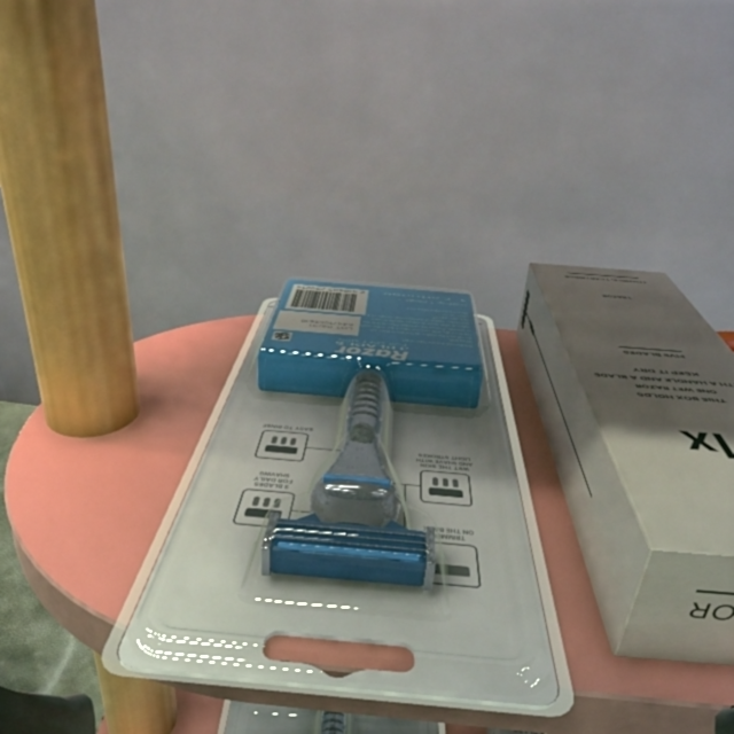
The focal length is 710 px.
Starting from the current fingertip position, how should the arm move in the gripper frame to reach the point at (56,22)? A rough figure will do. Left 0.08 m, up 0.09 m, forward 0.12 m
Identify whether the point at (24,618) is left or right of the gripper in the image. Left
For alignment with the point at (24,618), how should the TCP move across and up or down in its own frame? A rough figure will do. Left 0.19 m, down 0.18 m
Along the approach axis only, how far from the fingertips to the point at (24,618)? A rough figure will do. 0.28 m
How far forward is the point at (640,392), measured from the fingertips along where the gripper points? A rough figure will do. 0.13 m
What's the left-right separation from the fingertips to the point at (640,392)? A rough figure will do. Right 0.07 m
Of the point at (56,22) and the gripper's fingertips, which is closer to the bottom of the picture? The gripper's fingertips
